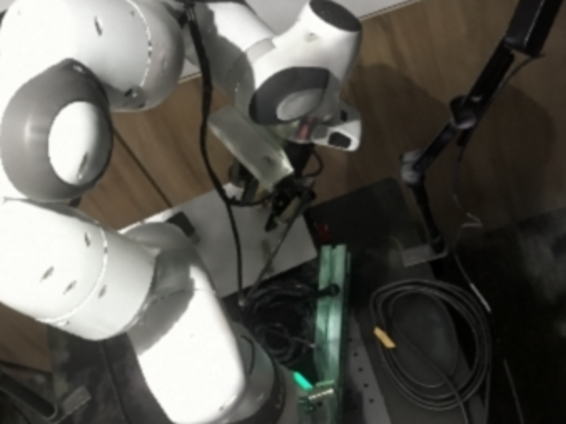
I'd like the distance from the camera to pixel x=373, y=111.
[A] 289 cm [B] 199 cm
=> B
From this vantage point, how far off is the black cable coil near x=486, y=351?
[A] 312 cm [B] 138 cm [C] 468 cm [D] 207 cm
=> B
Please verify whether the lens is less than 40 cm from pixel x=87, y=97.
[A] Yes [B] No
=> B
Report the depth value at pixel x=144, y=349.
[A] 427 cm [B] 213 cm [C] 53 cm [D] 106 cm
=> D
